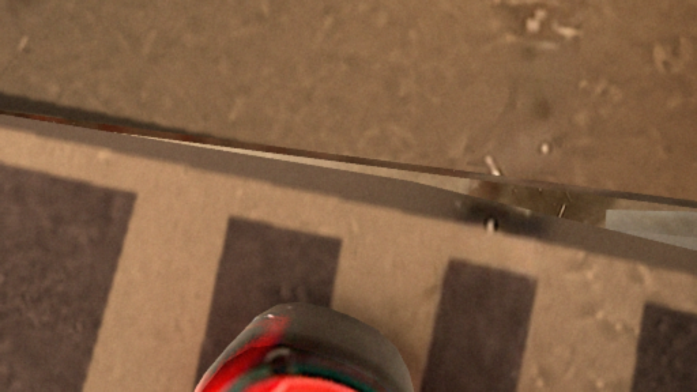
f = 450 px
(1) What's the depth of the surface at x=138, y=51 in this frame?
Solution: 16.1 centimeters
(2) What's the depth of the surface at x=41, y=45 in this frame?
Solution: 16.2 centimeters
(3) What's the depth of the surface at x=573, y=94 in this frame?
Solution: 15.5 centimeters
